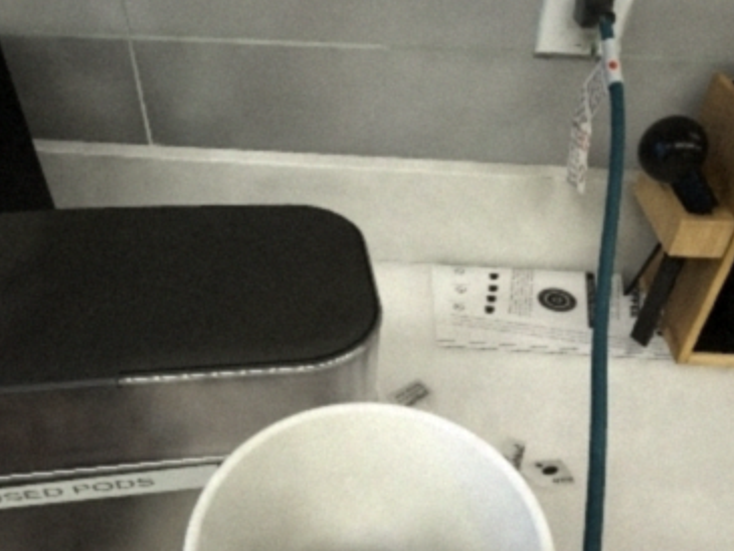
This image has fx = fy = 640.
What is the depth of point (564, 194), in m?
0.583
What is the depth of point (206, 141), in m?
0.608
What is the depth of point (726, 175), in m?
0.473
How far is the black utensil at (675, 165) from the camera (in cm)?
46.6
